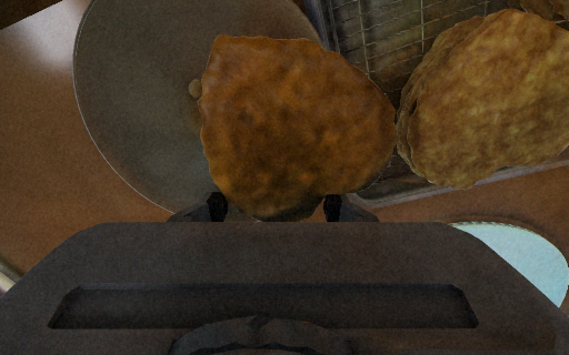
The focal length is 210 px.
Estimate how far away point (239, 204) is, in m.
0.16
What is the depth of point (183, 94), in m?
0.22
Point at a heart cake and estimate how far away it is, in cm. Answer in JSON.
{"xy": [328, 122], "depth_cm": 12.8}
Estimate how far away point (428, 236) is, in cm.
10.1
